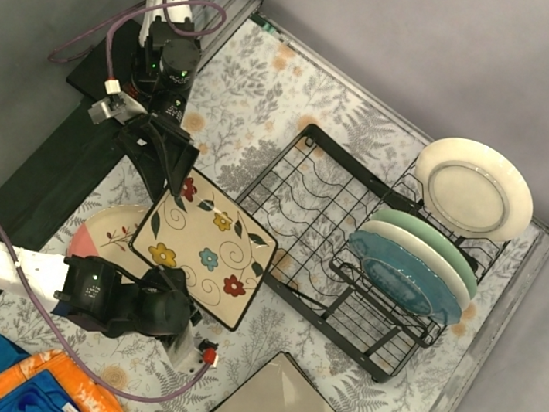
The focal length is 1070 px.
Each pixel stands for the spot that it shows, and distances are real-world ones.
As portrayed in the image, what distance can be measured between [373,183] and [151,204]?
40.6 cm

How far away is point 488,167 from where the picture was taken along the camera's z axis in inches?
64.41

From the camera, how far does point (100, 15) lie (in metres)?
2.022

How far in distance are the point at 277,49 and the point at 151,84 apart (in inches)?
11.61

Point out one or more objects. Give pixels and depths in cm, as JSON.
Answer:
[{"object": "blue plate", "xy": [414, 275], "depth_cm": 154.9}, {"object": "round plate", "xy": [484, 187], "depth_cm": 166.4}, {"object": "black dish rack", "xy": [339, 155], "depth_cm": 196.4}]

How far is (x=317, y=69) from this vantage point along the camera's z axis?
2.085 meters

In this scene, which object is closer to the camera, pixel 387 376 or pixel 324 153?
pixel 387 376

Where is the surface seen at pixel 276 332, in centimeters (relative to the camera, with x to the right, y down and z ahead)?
(0.3, 22.0, 185.5)

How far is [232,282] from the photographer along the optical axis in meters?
1.661

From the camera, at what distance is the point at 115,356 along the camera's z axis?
5.817 feet

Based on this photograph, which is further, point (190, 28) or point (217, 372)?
point (217, 372)

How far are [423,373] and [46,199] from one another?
0.729 meters

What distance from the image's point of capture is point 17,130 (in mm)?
1893

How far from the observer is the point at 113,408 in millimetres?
1698

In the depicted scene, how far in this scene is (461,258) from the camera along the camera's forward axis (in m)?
1.559

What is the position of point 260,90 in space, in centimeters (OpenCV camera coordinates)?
(-2.7, -22.1, 203.6)

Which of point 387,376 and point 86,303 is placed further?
point 387,376

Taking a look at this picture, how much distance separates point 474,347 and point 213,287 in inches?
22.64
